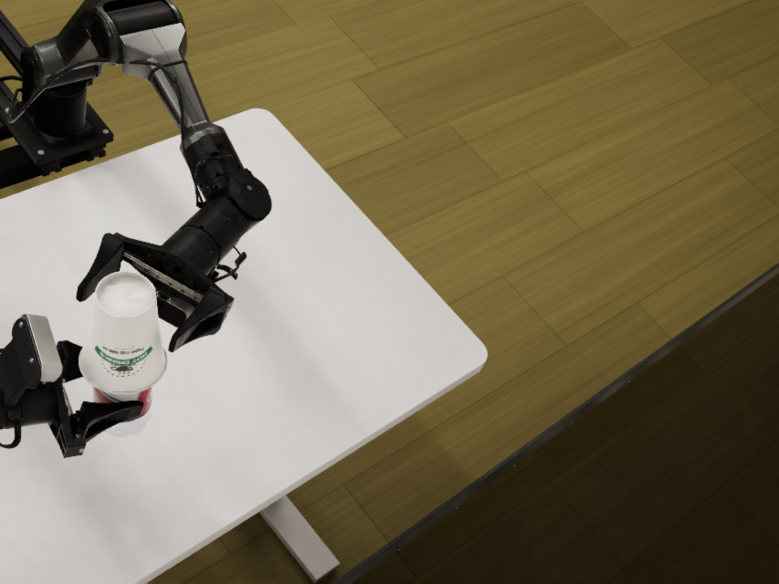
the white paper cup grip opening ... 0.07 metres
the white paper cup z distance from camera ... 1.06 metres
